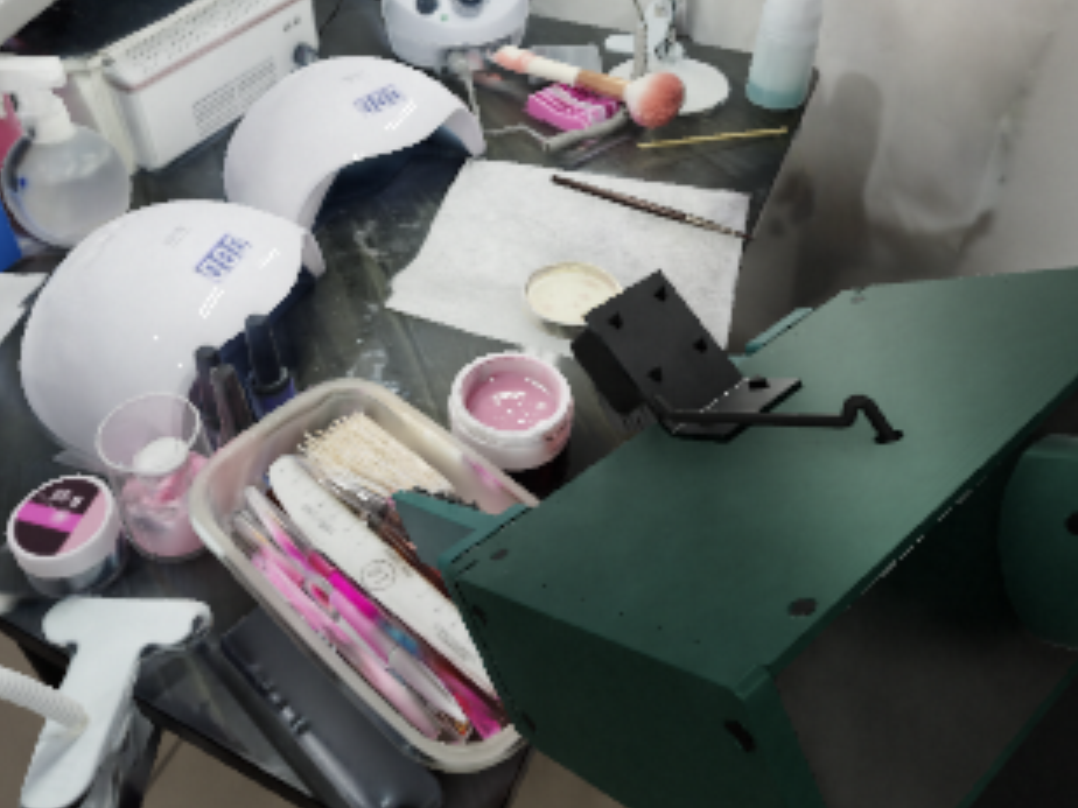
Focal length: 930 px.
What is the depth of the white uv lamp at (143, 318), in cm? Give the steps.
Actual size: about 17.3 cm
Edges: (45, 426), (248, 206)
Size in pixels = sqrt((248 - 45)^2 + (426 - 206)^2) = 299 px
Distance from the camera = focal length * actual size / size in pixels = 930 * 17.3 / 299 = 53.8 cm
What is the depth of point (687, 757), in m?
0.147
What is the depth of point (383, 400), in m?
0.490
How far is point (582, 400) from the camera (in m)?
0.544
